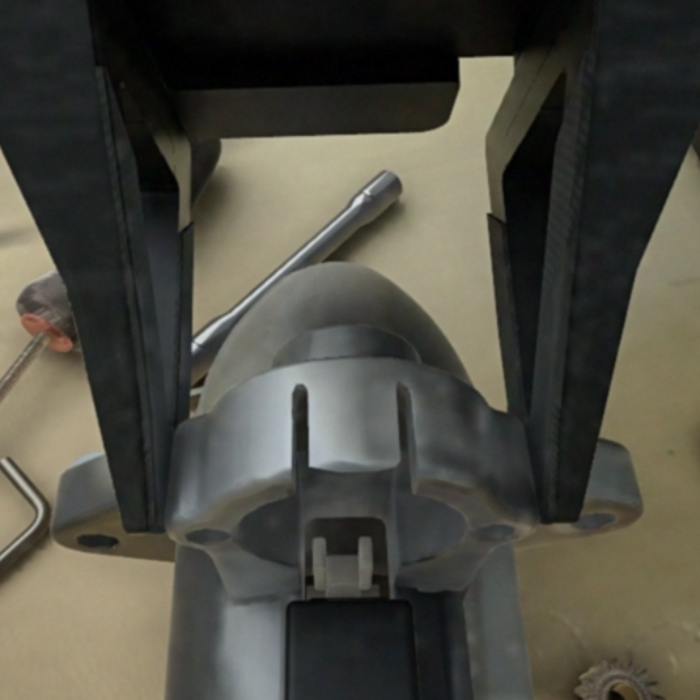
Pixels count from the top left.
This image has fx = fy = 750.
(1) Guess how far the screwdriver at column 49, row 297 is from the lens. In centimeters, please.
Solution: 24.3 cm.
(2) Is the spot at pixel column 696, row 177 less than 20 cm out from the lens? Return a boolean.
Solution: False
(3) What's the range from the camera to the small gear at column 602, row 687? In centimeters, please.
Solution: 19.9 cm.
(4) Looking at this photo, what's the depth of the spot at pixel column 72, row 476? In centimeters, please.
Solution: 17.3 cm.
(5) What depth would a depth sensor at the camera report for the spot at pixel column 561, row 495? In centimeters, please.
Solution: 10.1 cm.
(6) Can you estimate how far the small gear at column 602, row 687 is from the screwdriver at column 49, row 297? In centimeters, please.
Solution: 20.1 cm.
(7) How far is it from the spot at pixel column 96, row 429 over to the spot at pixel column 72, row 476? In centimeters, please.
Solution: 7.7 cm.
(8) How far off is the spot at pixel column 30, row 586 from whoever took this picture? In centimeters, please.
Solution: 21.9 cm.
